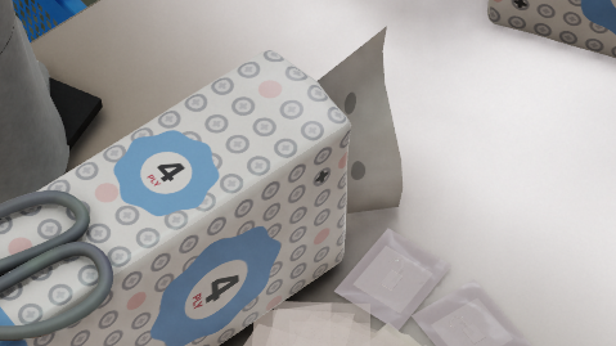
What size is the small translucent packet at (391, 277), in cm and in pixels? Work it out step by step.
Real size ≈ 5.3 cm
Edges: (365, 255), (421, 301)
Size in the image = sqrt((421 - 365)^2 + (301 - 255)^2) = 72 px
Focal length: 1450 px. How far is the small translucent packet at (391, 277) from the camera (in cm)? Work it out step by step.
Distance from the camera = focal length * real size / size in the image = 1450 * 5.3 / 72 = 106.7 cm
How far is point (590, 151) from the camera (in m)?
1.066
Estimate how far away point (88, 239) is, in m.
0.841
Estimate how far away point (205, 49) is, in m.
1.125
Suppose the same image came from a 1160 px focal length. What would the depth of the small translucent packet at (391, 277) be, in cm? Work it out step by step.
Distance from the camera = focal length * real size / size in the image = 1160 * 5.3 / 72 = 85.4 cm
